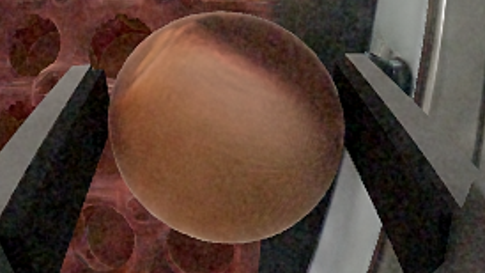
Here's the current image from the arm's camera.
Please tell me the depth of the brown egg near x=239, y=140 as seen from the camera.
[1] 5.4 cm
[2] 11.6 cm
1
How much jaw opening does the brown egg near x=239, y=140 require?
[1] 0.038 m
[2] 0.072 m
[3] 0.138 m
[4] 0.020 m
1
